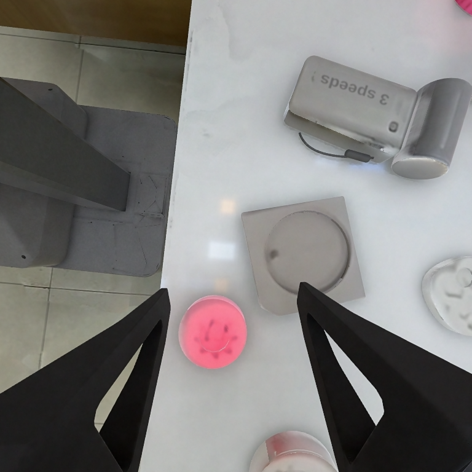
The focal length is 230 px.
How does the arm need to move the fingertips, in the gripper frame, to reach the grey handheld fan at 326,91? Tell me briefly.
That's 7.0cm to the right, 9.3cm up and 10.9cm forward.
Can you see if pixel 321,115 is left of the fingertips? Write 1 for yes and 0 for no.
0
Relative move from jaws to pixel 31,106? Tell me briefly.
Looks like 30.1cm to the left, 8.7cm up and 32.3cm forward.
